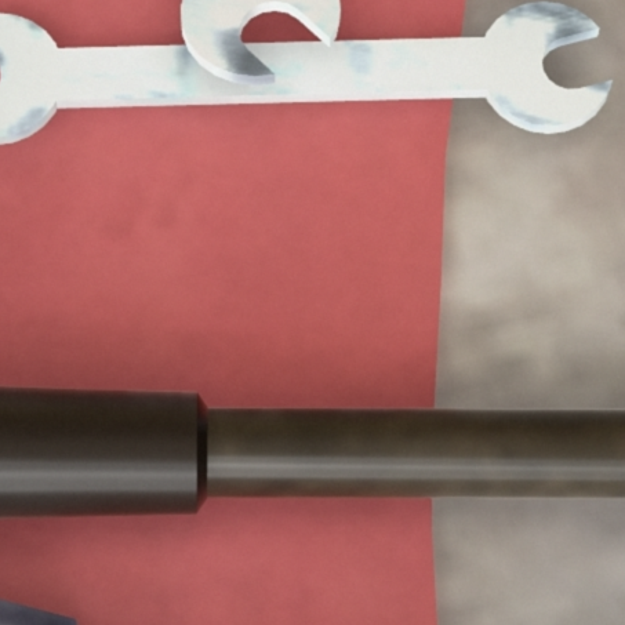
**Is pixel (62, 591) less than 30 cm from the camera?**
nope

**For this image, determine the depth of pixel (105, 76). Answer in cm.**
45 cm

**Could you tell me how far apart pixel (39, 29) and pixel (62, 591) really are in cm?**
10 cm

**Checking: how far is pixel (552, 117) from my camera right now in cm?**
45 cm

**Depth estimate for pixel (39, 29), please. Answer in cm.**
45 cm

